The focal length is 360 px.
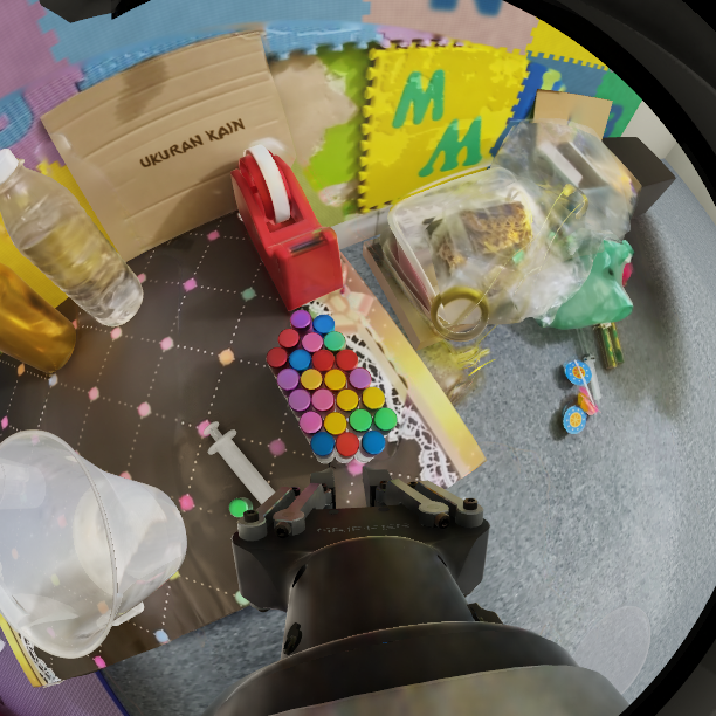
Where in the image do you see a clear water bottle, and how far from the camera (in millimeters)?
(101,279), 267 millimeters

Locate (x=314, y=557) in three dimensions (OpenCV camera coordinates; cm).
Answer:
(-1.1, 5.3, 8.5)

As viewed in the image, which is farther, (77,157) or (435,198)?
(435,198)

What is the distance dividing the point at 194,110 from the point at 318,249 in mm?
206

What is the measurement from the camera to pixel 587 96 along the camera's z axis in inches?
20.90

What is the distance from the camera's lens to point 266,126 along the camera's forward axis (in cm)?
33.5

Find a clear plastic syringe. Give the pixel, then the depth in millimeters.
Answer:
(254, 487), 273 millimeters

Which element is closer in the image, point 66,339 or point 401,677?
point 401,677

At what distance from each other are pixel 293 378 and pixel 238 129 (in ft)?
0.936

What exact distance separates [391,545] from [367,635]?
45 mm

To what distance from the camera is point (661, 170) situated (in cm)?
69.6

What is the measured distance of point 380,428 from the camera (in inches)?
9.39

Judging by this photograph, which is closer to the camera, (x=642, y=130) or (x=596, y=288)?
(x=596, y=288)

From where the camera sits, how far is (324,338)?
0.260 meters

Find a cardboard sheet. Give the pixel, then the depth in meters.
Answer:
[155, 135], 0.274 meters

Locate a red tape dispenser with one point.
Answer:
[267, 188]

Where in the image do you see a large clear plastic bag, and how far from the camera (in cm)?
(497, 242), 39.8 cm

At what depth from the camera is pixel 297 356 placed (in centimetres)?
25.4

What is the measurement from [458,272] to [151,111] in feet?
1.380

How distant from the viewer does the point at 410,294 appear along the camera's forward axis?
61.3 cm

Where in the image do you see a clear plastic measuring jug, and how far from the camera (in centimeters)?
(31, 531), 16.7 centimeters

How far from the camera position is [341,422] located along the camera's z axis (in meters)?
0.238

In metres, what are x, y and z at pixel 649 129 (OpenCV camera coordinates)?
(1.055, -0.858, 0.812)
